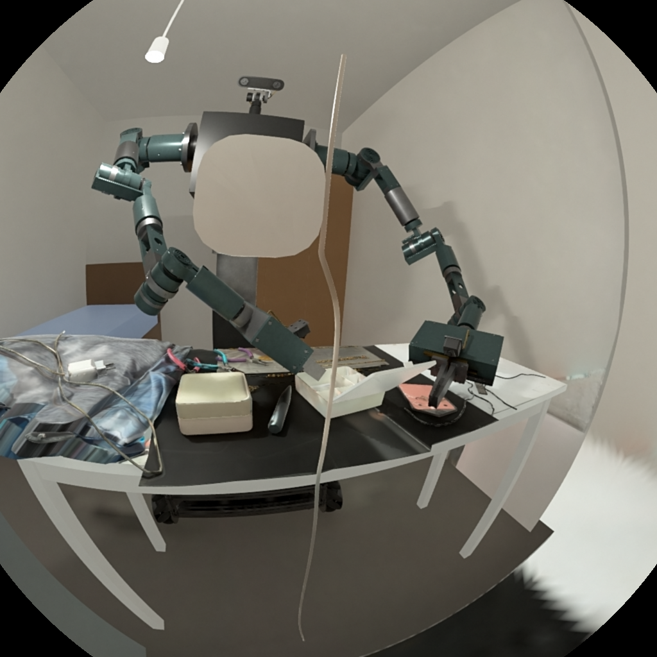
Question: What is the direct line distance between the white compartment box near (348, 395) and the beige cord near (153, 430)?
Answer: 252 millimeters

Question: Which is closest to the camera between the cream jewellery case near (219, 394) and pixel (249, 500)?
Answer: the cream jewellery case near (219, 394)

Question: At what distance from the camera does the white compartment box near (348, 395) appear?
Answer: 351 millimeters

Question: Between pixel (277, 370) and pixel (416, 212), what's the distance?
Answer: 627 millimeters

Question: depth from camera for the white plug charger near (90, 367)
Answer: 302 millimeters

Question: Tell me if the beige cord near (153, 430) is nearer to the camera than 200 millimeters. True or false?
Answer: false

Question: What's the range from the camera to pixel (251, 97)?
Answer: 666 millimeters

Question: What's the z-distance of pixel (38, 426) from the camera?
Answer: 179 millimeters

